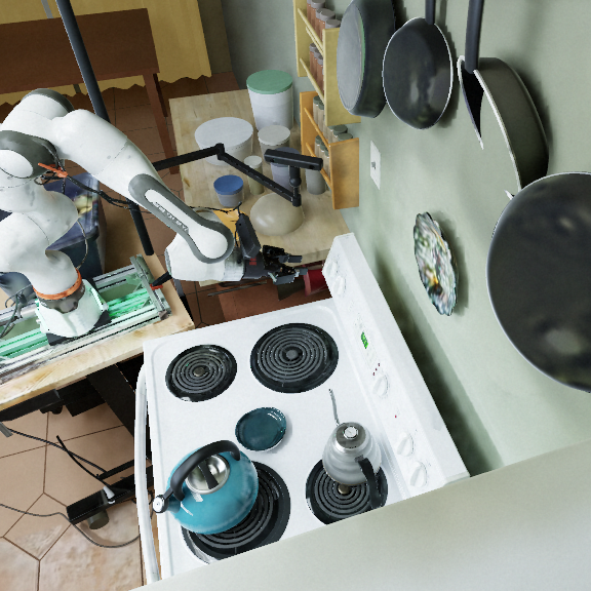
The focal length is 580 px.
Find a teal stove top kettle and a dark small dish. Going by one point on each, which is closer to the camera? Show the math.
Teal stove top kettle: pixel (237, 502), depth ≈ 122.7 cm
Dark small dish: pixel (266, 422), depth ≈ 146.6 cm
Compare the depths: 122.7 < 146.6
Closer to the camera: teal stove top kettle
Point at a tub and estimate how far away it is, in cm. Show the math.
Position in the image: (274, 88)
Edge pixels: (250, 101), (292, 99)
Size in pixels = √((292 - 250)² + (101 - 99)²) = 42 px
Physical size ≈ 16.7 cm
Distance = focal length · physical size / size in pixels = 580 · 16.7 / 42 = 230.6 cm
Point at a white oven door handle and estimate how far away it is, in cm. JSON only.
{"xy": [140, 447], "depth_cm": 149.5}
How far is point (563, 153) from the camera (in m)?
0.73
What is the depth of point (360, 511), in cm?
130.3
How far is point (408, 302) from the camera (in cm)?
151.9
